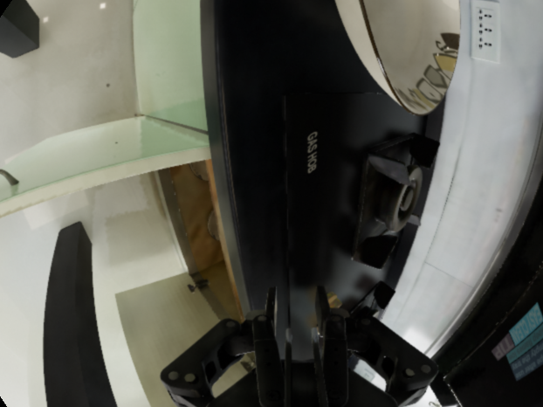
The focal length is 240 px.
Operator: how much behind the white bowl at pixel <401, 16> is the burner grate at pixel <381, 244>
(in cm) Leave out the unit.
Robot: 25.4
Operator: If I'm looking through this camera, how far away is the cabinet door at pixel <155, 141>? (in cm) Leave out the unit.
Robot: 26.5
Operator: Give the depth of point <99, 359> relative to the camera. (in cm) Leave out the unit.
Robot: 36.4
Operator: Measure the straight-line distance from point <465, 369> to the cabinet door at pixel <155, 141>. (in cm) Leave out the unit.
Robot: 89.4
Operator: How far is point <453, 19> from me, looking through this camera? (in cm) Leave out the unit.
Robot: 13.9
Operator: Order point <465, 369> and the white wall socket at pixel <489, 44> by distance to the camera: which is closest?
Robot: white wall socket at pixel <489, 44>
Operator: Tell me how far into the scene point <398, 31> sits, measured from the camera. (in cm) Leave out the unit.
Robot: 13.9
